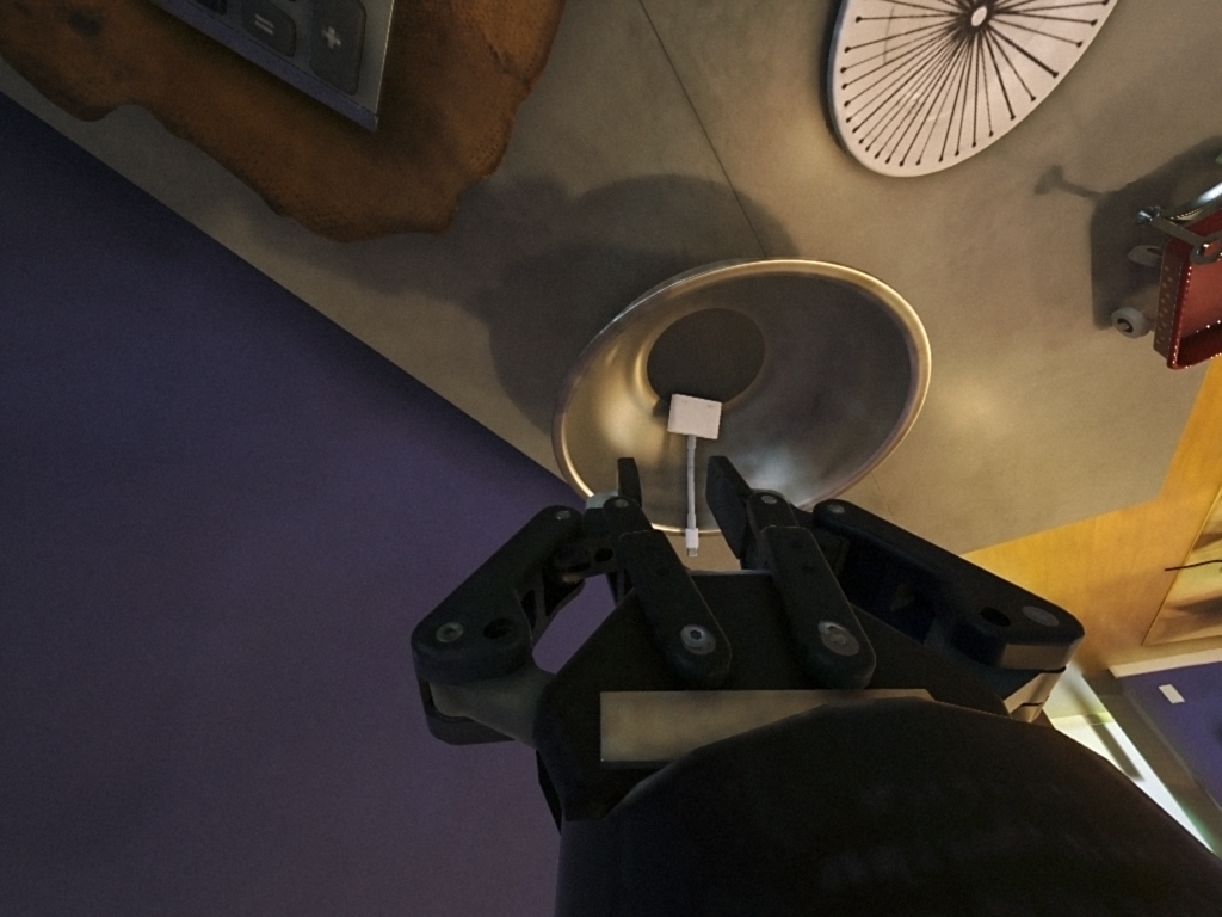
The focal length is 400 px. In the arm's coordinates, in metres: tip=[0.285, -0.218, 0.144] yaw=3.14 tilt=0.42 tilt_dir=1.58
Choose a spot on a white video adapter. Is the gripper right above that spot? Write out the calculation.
White video adapter: pixel (702, 418)
Spot straight below the gripper: (645, 332)
Offset right in the image ~ 0.044 m
Offset up in the image ~ -0.060 m
Image right, in the arm's axes = (cos(yaw), sin(yaw)) = (cos(3.14), sin(3.14)) = (-1.000, 0.002)
Image up, in the arm's axes = (-sin(yaw), cos(yaw)) = (-0.002, -1.000)
Move = offset right * image right + offset up * image up = 0.044 * (-1.000, 0.002) + (-0.060) * (-0.002, -1.000) = (-0.044, 0.060) m
Target = tip + move = (0.285, -0.218) + (-0.044, 0.060) = (0.241, -0.158) m
Distance to move = sqrt((-0.044)**2 + 0.060**2) = 0.074 m
Lined up (within 0.02 m)? 0.074 >= 0.02, so no
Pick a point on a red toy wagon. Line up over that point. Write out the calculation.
Red toy wagon: pixel (1192, 284)
Spot straight below the gripper: (645, 332)
Offset right in the image ~ 0.290 m
Offset up in the image ~ 0.039 m
Image right, in the arm's axes = (cos(yaw), sin(yaw)) = (cos(3.14), sin(3.14)) = (-1.000, 0.002)
Image up, in the arm's axes = (-sin(yaw), cos(yaw)) = (-0.002, -1.000)
Move = offset right * image right + offset up * image up = 0.290 * (-1.000, 0.002) + 0.039 * (-0.002, -1.000) = (-0.290, -0.038) m
Target = tip + move = (0.285, -0.218) + (-0.290, -0.038) = (-0.005, -0.256) m
Distance to move = sqrt((-0.290)**2 + (-0.038)**2) = 0.292 m
Lined up to begin with (within 0.02 m)? 0.292 >= 0.02, so no
